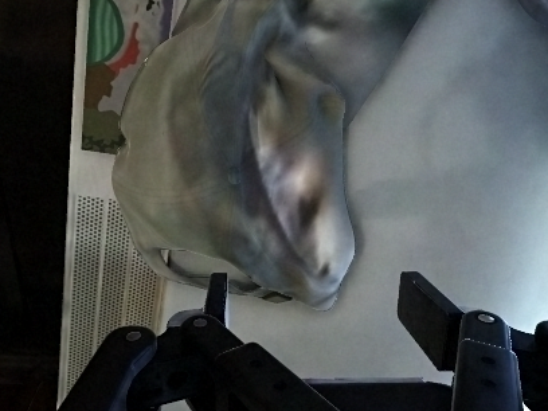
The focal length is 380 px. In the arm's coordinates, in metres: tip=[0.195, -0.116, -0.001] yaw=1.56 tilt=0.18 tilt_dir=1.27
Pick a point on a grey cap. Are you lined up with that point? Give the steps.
Grey cap: at (204, 164)
Going straight down, the gripper lands at: (266, 224)
Gap right in the image ≈ -0.039 m
Gap up in the image ≈ 0.045 m
Image right, in the arm's axes = (cos(yaw), sin(yaw)) = (cos(1.56), sin(1.56)) = (0.011, 1.000)
Image up, in the arm's axes = (-sin(yaw), cos(yaw)) = (-1.000, 0.011)
Move = gap right × image right + gap up × image up = -0.039 × (0.011, 1.000) + 0.045 × (-1.000, 0.011) = (-0.045, -0.039) m
New position = tip + move = (0.195, -0.116) + (-0.045, -0.039) = (0.150, -0.155) m
Distance to move = √((-0.045)² + (-0.039)²) = 0.060 m
Lined up (within 0.02 m)? 0.060 ≥ 0.02, so no
